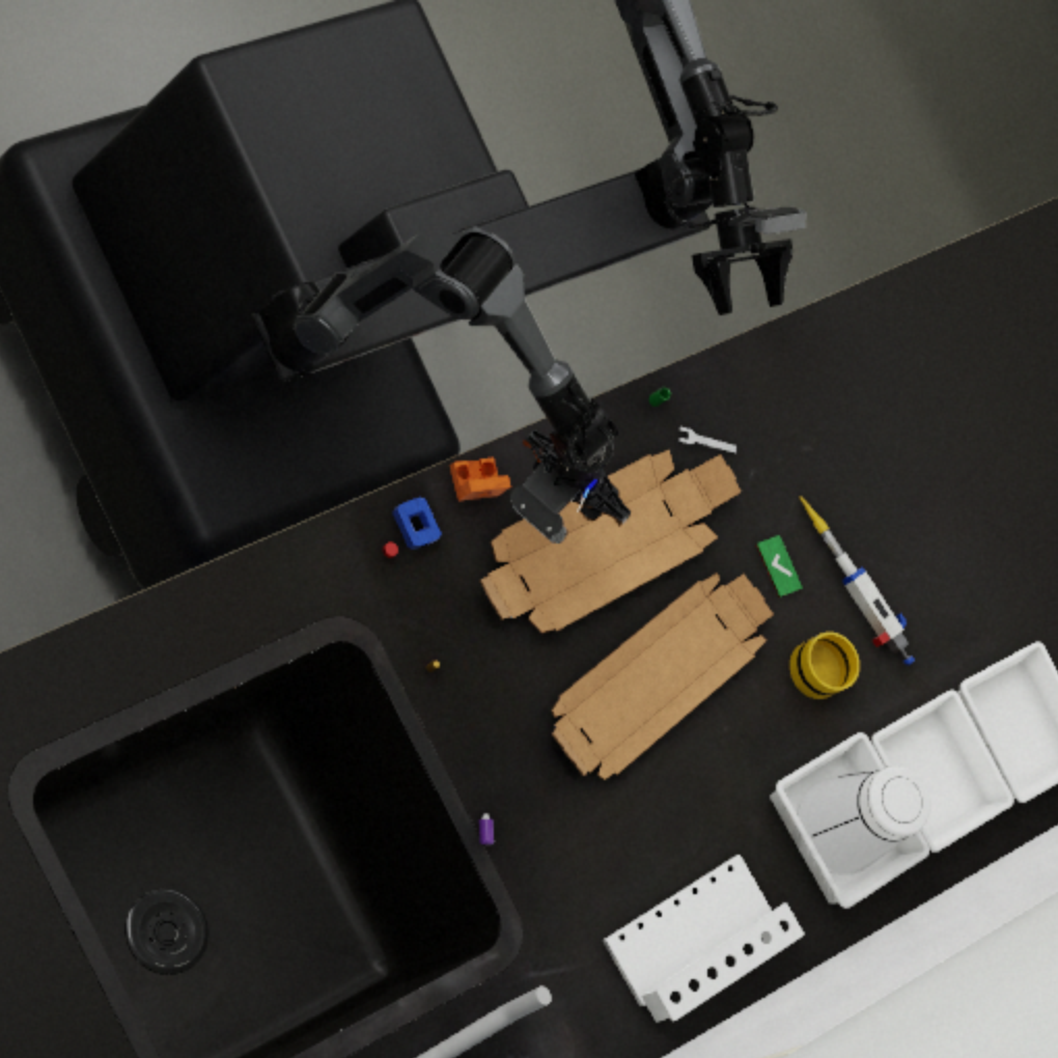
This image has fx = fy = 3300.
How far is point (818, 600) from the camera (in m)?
4.578
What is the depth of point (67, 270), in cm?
471.1
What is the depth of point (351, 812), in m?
4.389
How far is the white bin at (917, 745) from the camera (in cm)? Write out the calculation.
True size ≈ 18.3 cm
Edges: (910, 711), (975, 827)
Size in the image = √((975 - 910)² + (827 - 711)²) = 133 px
Depth = focal length × true size / size in the image = 3300 × 18.3 / 133 = 454.1 cm
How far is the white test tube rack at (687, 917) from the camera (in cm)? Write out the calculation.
True size ≈ 14.2 cm
Edges: (675, 894), (731, 983)
Size in the image = √((731 - 675)² + (983 - 894)²) = 105 px
Depth = focal length × true size / size in the image = 3300 × 14.2 / 105 = 446.3 cm
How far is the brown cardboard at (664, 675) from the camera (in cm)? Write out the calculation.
True size ≈ 12.6 cm
Edges: (632, 637), (692, 709)
Size in the image = √((692 - 632)² + (709 - 637)²) = 94 px
Depth = focal length × true size / size in the image = 3300 × 12.6 / 94 = 442.3 cm
